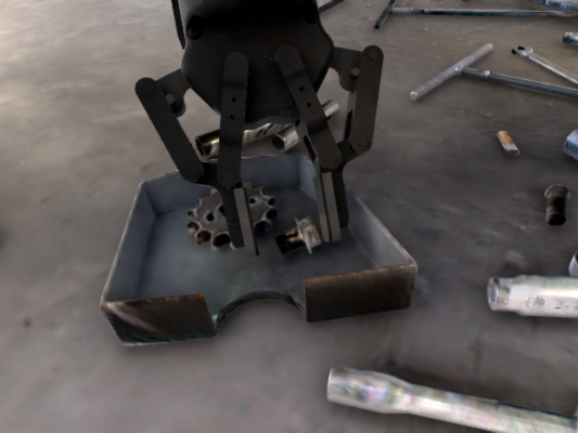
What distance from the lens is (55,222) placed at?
0.33 meters

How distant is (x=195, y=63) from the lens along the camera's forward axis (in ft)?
0.80

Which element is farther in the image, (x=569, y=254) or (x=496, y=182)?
(x=496, y=182)

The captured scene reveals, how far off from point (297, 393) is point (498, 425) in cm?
8.5

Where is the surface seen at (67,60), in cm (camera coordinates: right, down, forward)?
(-28.1, -19.9, 59.0)

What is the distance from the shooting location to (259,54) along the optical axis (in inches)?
9.67

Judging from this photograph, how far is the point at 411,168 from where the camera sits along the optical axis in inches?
13.70

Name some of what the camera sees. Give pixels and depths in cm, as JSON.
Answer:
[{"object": "small metal fastener", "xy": [296, 235], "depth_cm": 26.4}, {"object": "long thin metal rod", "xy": [403, 10], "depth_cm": 63.2}, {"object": "socket", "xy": [554, 302], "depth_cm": 22.2}]

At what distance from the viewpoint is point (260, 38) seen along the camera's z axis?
0.25 meters

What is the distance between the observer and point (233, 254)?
275 millimetres

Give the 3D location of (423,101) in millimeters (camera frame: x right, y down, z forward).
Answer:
(127, -109, 432)

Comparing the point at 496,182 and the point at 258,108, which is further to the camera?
the point at 496,182

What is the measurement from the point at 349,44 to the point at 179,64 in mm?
207

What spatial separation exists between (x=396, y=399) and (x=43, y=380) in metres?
0.17

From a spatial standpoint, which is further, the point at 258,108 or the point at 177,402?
the point at 258,108

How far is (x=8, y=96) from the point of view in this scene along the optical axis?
510mm

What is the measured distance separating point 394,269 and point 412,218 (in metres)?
0.09

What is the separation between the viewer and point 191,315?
0.736 feet
